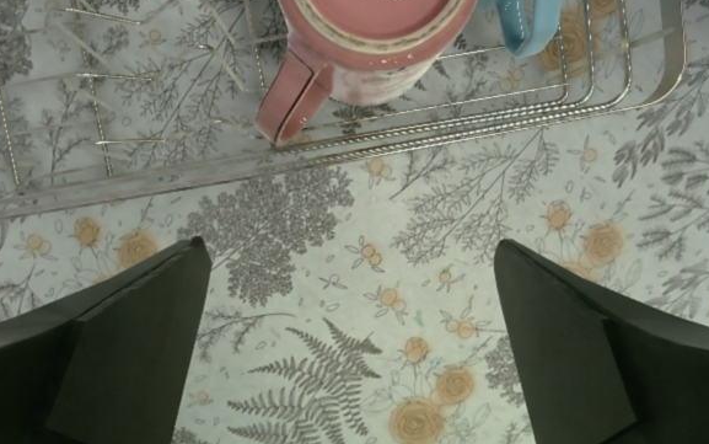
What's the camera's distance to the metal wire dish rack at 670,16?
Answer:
The scene depth at the metal wire dish rack at 670,16 is 23.5 cm.
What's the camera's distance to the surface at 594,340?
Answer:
The scene depth at the surface at 594,340 is 9.1 cm.
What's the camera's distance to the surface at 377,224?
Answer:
The scene depth at the surface at 377,224 is 35.4 cm.
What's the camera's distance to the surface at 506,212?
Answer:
The scene depth at the surface at 506,212 is 35.4 cm.
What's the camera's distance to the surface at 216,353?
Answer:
The scene depth at the surface at 216,353 is 36.3 cm.
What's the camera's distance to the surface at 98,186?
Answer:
The scene depth at the surface at 98,186 is 29.4 cm.
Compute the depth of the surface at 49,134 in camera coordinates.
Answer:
The surface at 49,134 lies at roughly 34.5 cm from the camera.
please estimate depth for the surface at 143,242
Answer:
The estimated depth of the surface at 143,242 from the camera is 35.4 cm.
